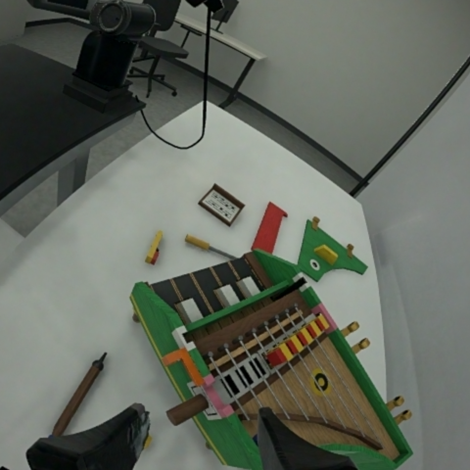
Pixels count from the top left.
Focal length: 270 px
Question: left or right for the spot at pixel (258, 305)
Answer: Right.

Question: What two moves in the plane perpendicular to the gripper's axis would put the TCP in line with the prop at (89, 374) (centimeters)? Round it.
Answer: 13 centimeters left; 4 centimeters down.

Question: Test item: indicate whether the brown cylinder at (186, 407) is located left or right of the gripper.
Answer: Left.

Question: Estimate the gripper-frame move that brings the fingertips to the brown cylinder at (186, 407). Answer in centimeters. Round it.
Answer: 2 centimeters left; 3 centimeters down; 6 centimeters forward.

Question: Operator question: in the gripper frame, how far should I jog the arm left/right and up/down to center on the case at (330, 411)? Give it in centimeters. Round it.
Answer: 12 centimeters right; 7 centimeters down.

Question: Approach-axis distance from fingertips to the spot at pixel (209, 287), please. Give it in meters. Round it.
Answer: 0.17 meters.

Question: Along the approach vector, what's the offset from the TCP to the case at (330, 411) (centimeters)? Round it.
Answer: 11 centimeters.

